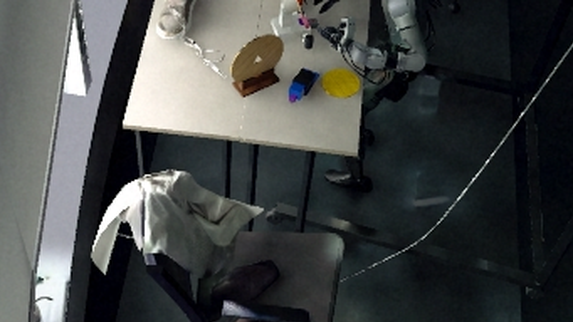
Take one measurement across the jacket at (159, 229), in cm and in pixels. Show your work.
Real span ≈ 43.4 cm
Endpoints: (110, 206), (229, 263)
Span in the image = sqrt((229 - 110)^2 + (263 - 206)^2) = 132 px
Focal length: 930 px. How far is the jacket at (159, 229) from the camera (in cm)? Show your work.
Distance = focal length * real span / span in the image = 930 * 43.4 / 132 = 305.8 cm
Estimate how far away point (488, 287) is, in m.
3.695
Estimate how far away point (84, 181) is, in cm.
340.2
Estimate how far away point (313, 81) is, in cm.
321.8
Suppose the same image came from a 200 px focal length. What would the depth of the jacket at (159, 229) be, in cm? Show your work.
Distance = focal length * real span / span in the image = 200 * 43.4 / 132 = 65.8 cm
